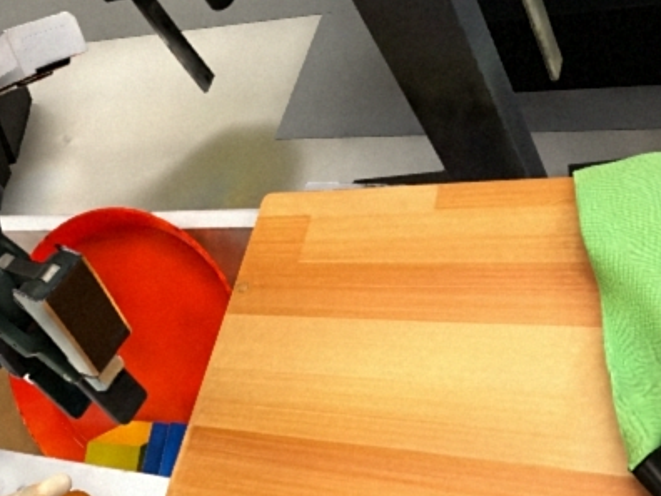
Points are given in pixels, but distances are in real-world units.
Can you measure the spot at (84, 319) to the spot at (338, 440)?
Best guess: 12.6 cm.
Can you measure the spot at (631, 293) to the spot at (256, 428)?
Best guess: 17.8 cm.
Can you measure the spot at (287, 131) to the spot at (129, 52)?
Best guess: 52.0 cm.
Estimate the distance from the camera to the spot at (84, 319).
Roughly 37.5 cm.
